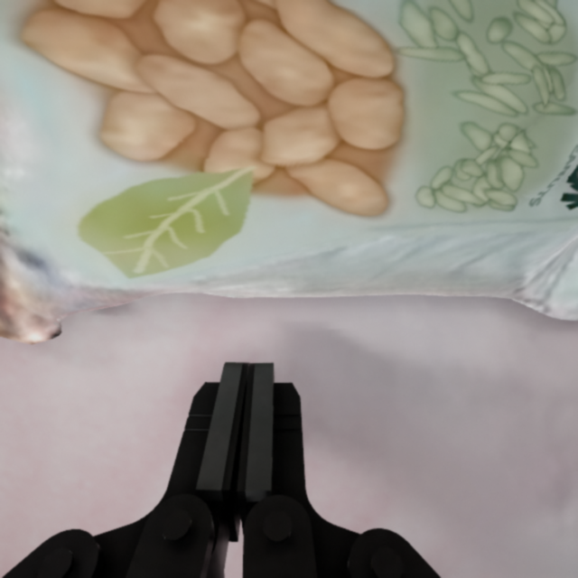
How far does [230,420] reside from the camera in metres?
0.086

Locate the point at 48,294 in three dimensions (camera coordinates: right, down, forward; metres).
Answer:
(-0.068, 0.002, 0.106)

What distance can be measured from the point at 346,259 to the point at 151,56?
0.201ft

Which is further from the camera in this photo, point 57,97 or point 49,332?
point 49,332

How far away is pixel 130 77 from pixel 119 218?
31 mm

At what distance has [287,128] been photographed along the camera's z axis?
0.256ft

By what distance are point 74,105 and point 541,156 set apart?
0.101 meters

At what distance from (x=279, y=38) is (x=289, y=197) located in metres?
0.030

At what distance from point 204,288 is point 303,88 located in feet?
0.187

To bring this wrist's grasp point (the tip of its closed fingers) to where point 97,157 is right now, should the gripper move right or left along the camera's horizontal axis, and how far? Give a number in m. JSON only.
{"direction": "left", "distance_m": 0.032}

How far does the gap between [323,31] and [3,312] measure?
11.1 centimetres

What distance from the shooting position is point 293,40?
7.2 centimetres

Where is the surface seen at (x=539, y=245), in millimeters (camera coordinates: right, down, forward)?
(66, -11, 98)

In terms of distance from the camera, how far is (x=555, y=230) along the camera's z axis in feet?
0.306

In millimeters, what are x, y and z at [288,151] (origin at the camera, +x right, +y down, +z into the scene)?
(0, -29, 80)

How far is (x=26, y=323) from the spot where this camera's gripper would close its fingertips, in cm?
6.8

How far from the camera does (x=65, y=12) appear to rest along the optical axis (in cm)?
7.4

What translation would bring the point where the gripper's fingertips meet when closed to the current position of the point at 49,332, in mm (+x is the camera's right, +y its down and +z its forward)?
(-58, -19, 5)

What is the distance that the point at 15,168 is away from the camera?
9.1 cm

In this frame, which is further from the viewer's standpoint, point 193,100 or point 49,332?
point 49,332

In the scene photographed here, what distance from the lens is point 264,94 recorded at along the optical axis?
7.6cm

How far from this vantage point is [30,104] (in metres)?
0.083

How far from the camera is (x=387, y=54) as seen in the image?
0.236ft

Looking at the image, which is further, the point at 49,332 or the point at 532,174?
the point at 49,332
